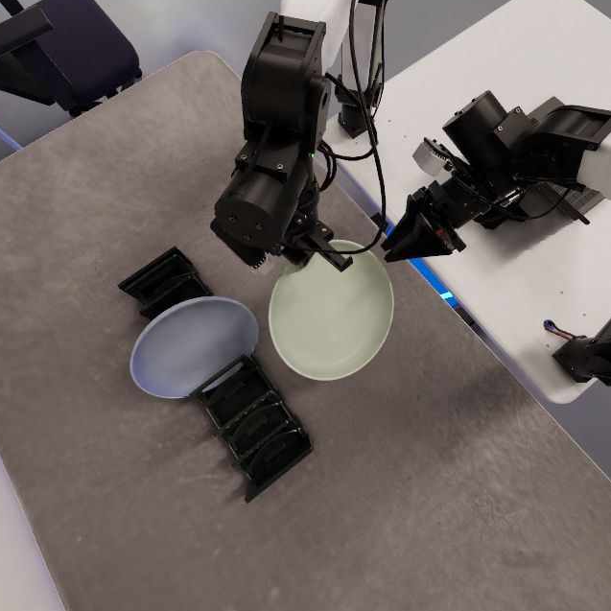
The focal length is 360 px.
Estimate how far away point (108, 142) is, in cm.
78.4
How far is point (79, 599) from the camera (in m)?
0.536
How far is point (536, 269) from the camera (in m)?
0.655
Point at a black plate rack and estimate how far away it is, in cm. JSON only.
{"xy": [247, 423], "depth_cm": 58.0}
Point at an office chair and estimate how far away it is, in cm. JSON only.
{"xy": [2, 57], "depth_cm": 114.9}
